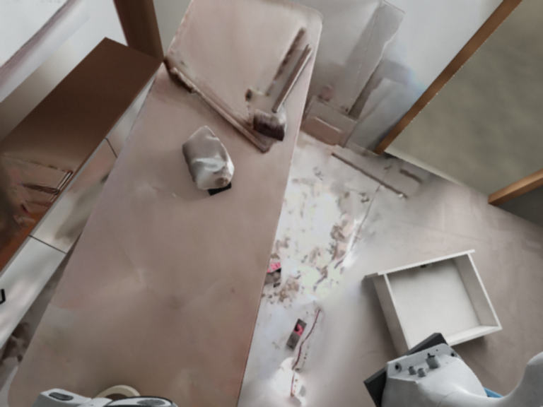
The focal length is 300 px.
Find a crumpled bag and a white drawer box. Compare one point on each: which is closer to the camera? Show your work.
Crumpled bag: at (203, 150), depth ≈ 68.9 cm
White drawer box: at (447, 297), depth ≈ 186.2 cm
Compare the depths: 68.9 < 186.2
Answer: crumpled bag
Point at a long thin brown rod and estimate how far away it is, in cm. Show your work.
Pixel: (173, 73)
Edge pixels: (170, 69), (264, 151)
Size in the image = √((264 - 170)² + (151 - 69)²) = 125 px
Real size ≈ 33.8 cm
Depth = focal length · real size / size in the image = 300 · 33.8 / 125 = 81.1 cm
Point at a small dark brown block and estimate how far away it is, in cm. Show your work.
Pixel: (267, 127)
Edge pixels: (253, 119), (285, 130)
Size in the image = √((285 - 253)² + (130 - 119)²) = 34 px
Real size ≈ 8.9 cm
Depth = focal length · real size / size in the image = 300 · 8.9 / 34 = 78.5 cm
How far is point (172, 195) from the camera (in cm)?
69.5
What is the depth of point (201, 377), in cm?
56.6
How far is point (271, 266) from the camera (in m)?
1.78
